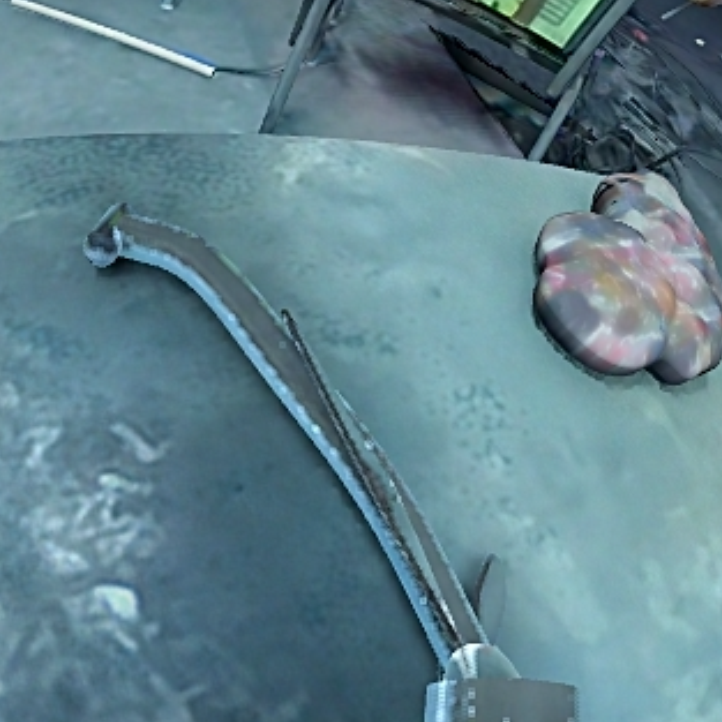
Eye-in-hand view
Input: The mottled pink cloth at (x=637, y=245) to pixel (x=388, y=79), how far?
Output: 86.2 centimeters
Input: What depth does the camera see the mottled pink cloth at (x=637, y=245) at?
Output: 36.0 centimeters
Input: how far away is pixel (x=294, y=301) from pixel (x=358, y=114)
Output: 80.5 centimeters
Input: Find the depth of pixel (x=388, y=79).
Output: 109.8 centimeters
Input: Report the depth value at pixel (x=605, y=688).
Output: 25.0 centimeters
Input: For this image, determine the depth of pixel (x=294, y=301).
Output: 29.9 centimeters
